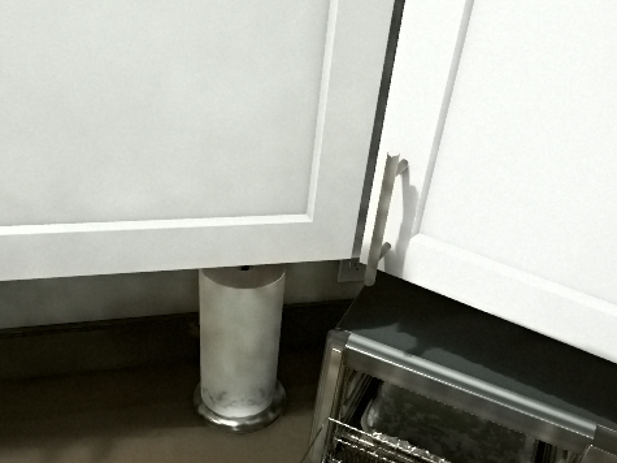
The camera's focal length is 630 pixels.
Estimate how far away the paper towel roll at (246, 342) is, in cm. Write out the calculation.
Physical size ≈ 12.7 cm
Edges: (200, 342), (279, 342)
Size in pixels = 279 − 200 = 79 px
Distance = focal length × physical size ÷ size in pixels = 630 × 12.7 ÷ 79 = 101.3 cm
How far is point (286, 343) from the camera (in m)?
1.253
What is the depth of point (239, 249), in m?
0.699
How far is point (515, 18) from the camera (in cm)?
54.8
